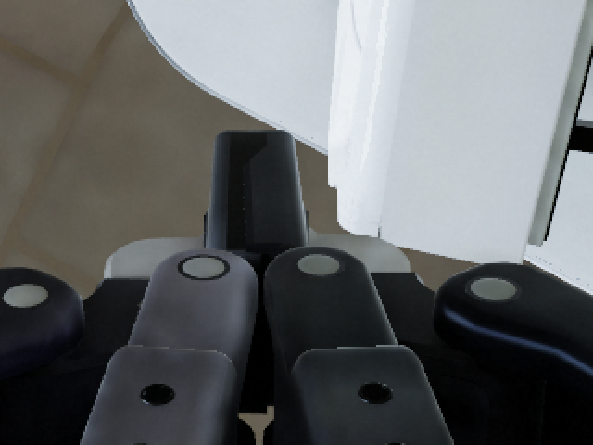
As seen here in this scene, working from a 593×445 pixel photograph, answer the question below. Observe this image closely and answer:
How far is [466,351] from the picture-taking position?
0.509 ft

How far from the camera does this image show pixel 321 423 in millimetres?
131

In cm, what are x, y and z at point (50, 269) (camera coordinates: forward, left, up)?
(137.2, 22.5, -4.3)

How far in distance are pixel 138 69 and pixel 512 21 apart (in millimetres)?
1088

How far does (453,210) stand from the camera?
0.26 m

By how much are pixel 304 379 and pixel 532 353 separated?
1.02 inches

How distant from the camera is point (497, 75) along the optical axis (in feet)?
0.84

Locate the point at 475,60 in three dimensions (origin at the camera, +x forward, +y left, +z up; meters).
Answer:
(0.256, -0.031, 0.028)

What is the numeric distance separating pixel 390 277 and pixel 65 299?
0.123 feet

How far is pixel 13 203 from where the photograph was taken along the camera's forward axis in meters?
1.36

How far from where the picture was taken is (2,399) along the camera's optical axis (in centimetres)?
15.5

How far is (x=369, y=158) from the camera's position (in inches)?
10.31

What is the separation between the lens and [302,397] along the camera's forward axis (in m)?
0.14

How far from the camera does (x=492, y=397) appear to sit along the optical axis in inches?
6.19

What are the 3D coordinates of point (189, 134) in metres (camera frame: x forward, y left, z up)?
(1.337, 0.096, 0.079)
